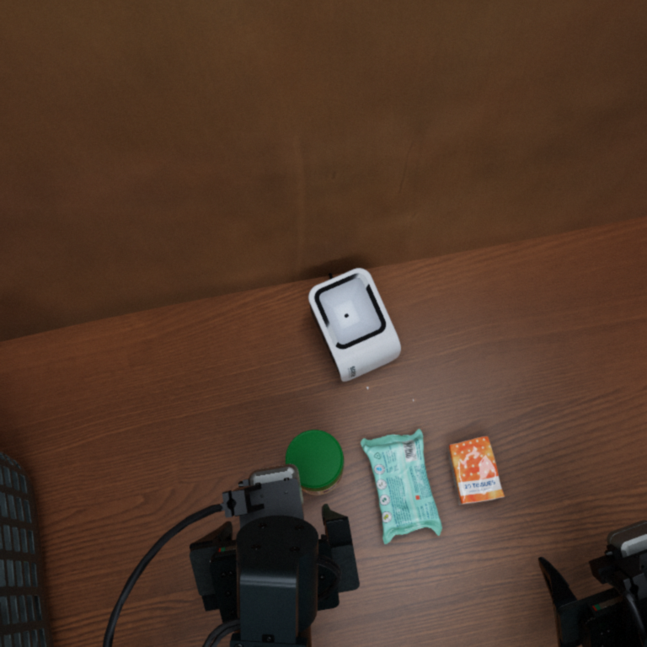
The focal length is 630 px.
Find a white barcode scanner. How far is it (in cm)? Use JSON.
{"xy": [343, 328], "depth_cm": 78.4}
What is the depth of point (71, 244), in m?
0.710
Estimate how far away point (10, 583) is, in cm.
73.3
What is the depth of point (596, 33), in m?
0.567
